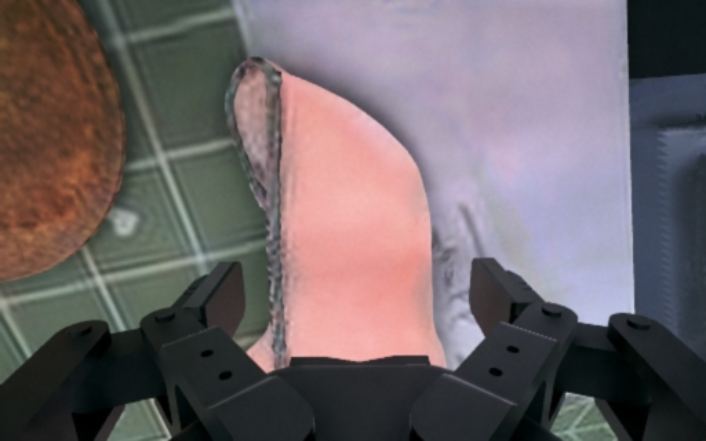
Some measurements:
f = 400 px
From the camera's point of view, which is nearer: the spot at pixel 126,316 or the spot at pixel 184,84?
spot at pixel 184,84
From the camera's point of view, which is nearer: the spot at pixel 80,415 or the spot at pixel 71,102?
spot at pixel 80,415
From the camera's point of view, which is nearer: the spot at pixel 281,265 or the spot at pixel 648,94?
spot at pixel 281,265
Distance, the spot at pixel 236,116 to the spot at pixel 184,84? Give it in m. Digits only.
0.026
